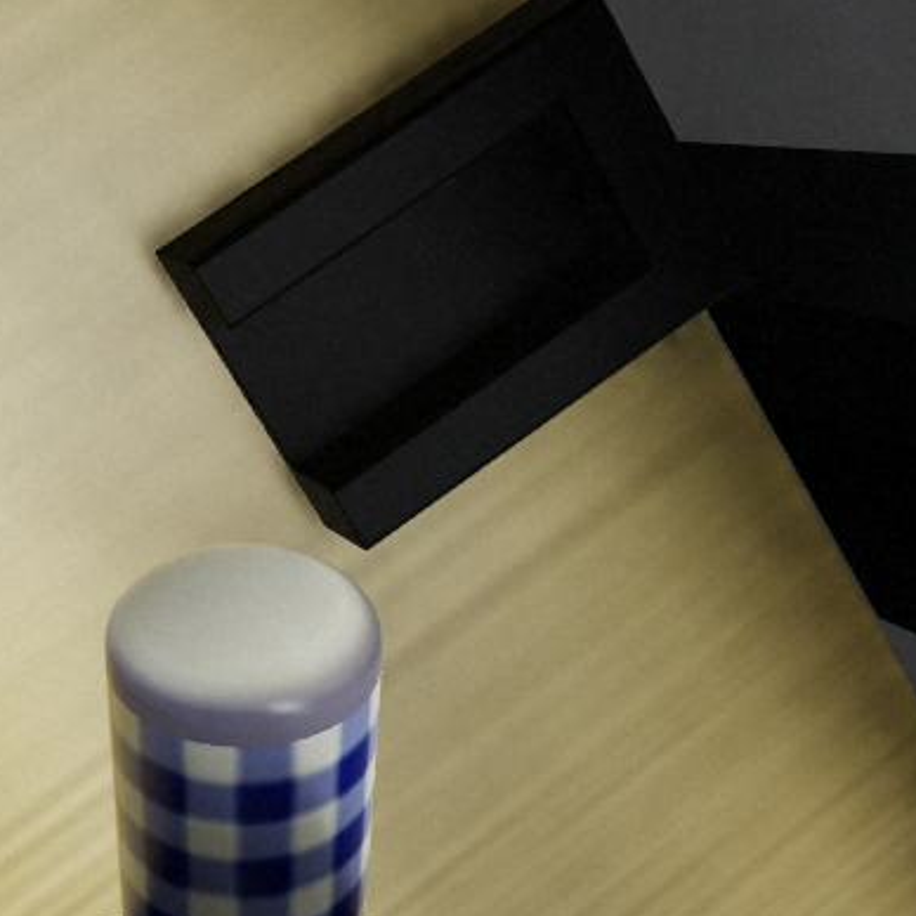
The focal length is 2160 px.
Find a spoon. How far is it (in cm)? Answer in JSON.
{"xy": [246, 636], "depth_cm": 11.5}
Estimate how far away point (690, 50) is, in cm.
89.9
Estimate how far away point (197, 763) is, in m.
0.12
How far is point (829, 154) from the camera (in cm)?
76.0
